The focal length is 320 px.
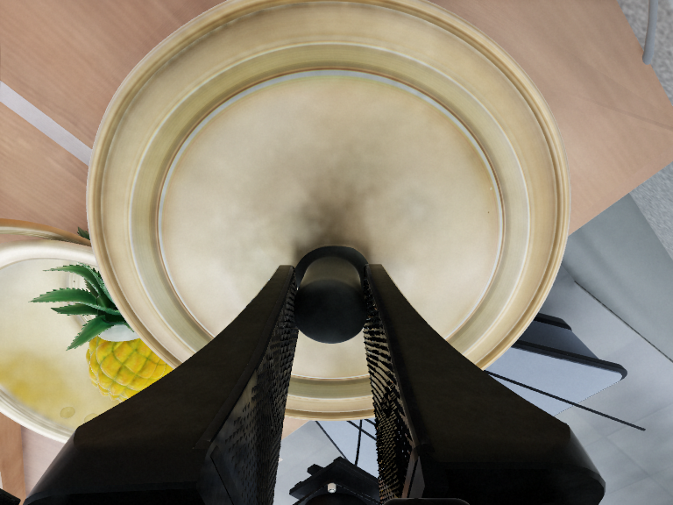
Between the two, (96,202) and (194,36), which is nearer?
(194,36)

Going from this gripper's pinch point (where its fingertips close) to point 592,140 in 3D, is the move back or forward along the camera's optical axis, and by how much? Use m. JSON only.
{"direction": "forward", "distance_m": 0.091}

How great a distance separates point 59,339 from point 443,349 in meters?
0.298

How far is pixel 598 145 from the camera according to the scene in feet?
0.661

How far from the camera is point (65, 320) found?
0.250 m

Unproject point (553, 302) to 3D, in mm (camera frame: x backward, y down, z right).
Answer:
(-1144, 176, 772)

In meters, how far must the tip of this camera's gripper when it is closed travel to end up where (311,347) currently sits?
0.042

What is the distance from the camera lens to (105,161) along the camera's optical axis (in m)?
0.100

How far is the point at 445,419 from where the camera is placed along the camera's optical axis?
0.147 feet

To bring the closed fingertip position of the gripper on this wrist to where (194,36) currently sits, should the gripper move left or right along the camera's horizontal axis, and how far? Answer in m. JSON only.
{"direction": "left", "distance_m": 0.035}

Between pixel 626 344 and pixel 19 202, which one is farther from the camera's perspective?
pixel 626 344

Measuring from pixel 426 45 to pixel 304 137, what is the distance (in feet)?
0.136

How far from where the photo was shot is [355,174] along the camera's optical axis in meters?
0.102

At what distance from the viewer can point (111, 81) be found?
18.7 centimetres

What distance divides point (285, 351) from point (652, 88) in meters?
0.254

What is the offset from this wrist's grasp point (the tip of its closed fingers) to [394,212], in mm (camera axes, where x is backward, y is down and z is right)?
(0, -24, 21)

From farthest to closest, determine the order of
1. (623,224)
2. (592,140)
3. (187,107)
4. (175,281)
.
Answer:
(623,224), (592,140), (175,281), (187,107)

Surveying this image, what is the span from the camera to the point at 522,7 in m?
0.171

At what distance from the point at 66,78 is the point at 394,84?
0.202 m

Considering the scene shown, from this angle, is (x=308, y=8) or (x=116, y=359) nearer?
(x=308, y=8)

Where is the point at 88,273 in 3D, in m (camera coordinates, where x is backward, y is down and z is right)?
(-0.202, 0.013, -0.156)

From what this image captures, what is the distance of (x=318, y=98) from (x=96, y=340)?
0.214 meters

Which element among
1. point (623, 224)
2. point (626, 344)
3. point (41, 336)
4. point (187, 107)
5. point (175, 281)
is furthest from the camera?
point (626, 344)

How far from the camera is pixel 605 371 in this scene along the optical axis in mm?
887

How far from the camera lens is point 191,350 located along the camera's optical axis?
13.9 cm

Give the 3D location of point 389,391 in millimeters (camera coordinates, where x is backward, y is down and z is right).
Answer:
(-63, 27, 10)

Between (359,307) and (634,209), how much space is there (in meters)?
0.404
